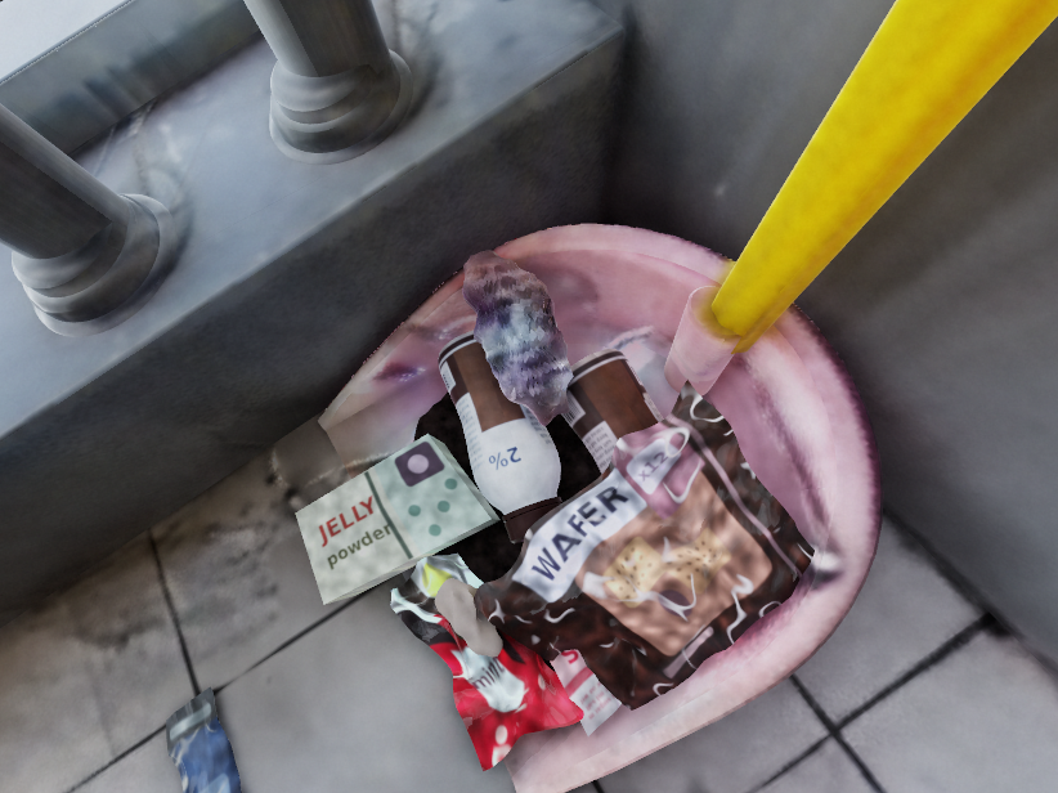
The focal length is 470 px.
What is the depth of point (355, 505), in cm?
29.6
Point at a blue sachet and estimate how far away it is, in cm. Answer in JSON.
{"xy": [191, 753], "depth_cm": 30.0}
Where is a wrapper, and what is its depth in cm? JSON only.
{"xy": [577, 690], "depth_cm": 25.6}
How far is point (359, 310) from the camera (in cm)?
29.7
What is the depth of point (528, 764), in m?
0.271
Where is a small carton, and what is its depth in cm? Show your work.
Location: (361, 546)
Edges: (309, 558), (467, 475)
Span in pixels = √((467 - 309)² + (558 - 475)²) = 178 px
Physical span ≈ 11.0 cm
Distance from the camera = focal length · physical span / span in pixels = 470 · 11.0 / 178 = 29.0 cm
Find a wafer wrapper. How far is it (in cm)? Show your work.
Location: (681, 505)
Edges: (541, 656), (755, 474)
Span in pixels = √((755 - 541)² + (656 - 474)²) = 281 px
Physical span ≈ 14.9 cm
Distance from the camera = focal length · physical span / span in pixels = 470 · 14.9 / 281 = 24.9 cm
